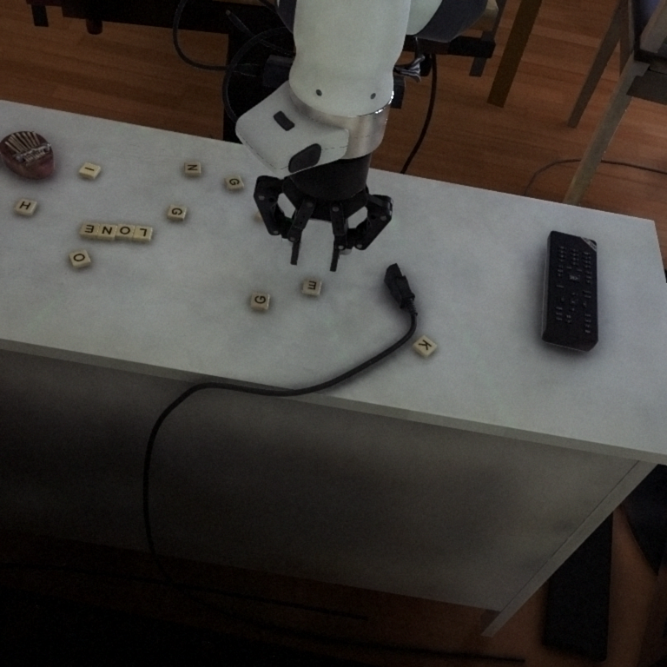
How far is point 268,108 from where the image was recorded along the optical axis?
2.162 feet

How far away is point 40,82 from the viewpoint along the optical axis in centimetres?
198.9

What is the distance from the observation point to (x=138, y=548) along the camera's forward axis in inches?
45.90

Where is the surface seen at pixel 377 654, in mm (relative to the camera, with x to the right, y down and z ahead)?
(69, 507, 1239)

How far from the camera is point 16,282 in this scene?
2.666 feet

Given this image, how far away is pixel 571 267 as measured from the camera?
0.902 meters

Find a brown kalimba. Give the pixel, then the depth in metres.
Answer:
(26, 152), 0.893 metres

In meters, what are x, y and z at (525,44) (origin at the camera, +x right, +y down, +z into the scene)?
(0.497, -0.750, 2.036)

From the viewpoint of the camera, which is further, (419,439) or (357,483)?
(357,483)

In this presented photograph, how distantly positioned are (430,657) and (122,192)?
2.810 ft

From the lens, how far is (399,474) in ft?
2.961

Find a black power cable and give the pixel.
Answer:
(391, 277)

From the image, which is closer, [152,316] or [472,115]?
[152,316]

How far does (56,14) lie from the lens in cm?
217.8

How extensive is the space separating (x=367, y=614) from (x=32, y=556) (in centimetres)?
54.8

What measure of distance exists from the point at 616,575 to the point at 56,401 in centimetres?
101.4

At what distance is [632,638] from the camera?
4.302 feet

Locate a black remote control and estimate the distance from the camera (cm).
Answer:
(576, 263), 90.5 cm

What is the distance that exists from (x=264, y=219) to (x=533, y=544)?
547 millimetres

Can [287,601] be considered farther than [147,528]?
Yes
